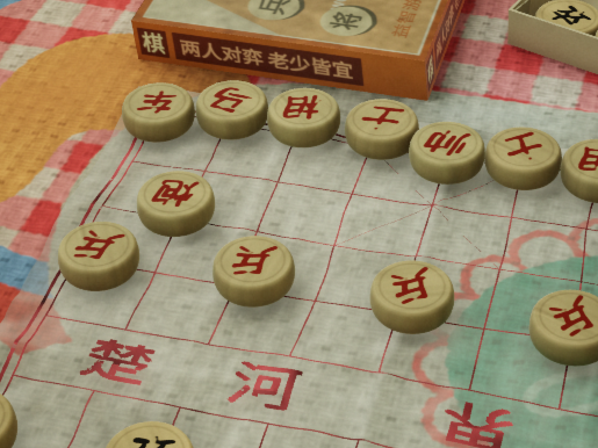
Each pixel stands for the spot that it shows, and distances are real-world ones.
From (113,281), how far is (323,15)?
165 millimetres

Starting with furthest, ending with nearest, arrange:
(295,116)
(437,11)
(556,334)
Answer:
(437,11), (295,116), (556,334)

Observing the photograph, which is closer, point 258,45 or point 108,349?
point 108,349

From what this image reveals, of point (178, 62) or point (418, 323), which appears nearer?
point (418, 323)

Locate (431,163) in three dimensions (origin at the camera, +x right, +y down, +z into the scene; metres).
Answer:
(0.049, -0.023, 0.575)

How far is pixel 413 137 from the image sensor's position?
58.6cm

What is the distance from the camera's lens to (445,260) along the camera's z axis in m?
0.550

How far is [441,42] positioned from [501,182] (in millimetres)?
90

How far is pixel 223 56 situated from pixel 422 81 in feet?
0.275

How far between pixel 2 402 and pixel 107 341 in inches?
1.90

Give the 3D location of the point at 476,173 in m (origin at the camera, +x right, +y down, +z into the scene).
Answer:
(0.067, -0.019, 0.582)

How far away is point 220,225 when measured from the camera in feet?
1.864

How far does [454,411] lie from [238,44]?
0.206 meters

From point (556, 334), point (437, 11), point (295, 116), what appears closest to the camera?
point (556, 334)

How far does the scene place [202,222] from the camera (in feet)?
1.842

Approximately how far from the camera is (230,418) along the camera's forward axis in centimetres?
49.7

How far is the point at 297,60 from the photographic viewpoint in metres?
0.631

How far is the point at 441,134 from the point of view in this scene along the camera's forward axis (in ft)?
1.927

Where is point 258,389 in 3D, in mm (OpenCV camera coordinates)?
(-13, 54, 506)

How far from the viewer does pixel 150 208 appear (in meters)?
0.559

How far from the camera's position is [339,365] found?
512 millimetres

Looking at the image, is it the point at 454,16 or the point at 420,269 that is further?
the point at 454,16

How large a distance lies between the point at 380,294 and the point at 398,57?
0.431 ft
